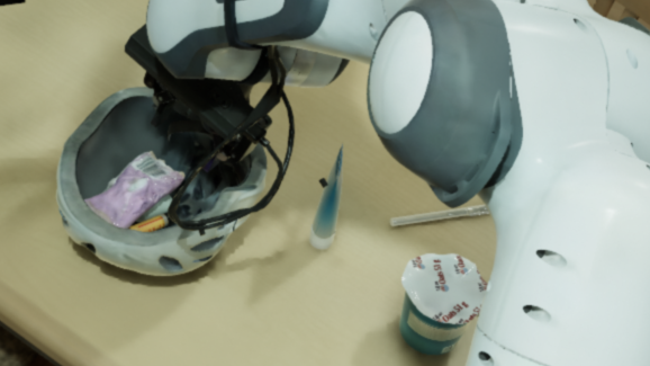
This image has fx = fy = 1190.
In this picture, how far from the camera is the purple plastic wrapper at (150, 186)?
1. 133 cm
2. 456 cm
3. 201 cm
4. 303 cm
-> 1. 133 cm
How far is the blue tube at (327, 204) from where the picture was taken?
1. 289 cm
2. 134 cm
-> 2. 134 cm
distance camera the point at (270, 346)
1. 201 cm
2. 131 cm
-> 2. 131 cm
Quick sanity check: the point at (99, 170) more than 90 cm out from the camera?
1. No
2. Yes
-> 2. Yes
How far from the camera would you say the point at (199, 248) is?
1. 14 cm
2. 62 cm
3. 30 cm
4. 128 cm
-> 4. 128 cm
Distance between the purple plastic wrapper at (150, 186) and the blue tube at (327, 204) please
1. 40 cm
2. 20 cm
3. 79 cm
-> 2. 20 cm
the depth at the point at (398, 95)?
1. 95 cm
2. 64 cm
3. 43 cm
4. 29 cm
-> 2. 64 cm
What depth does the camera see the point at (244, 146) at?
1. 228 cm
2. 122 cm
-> 2. 122 cm
